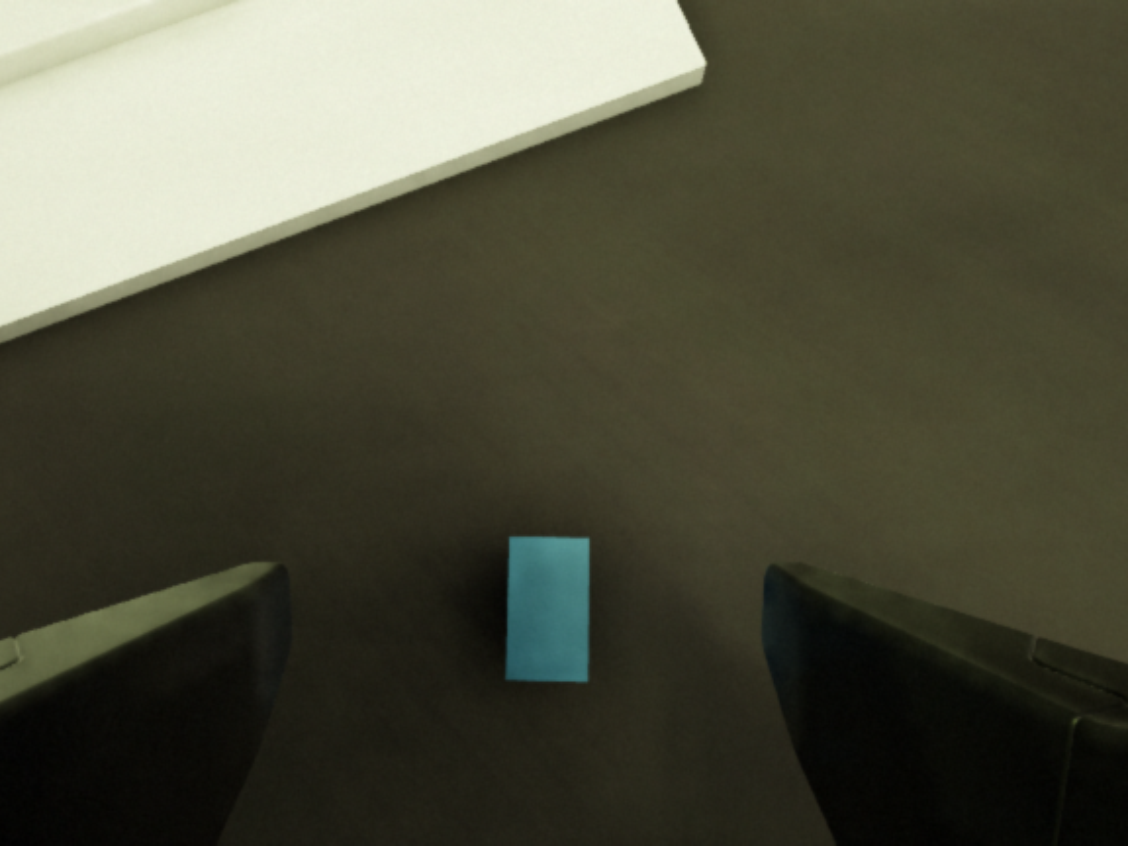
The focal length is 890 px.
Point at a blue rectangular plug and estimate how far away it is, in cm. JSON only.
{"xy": [557, 598], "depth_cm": 13.1}
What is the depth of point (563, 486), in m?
0.162
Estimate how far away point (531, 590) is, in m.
0.132
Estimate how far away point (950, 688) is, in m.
0.065
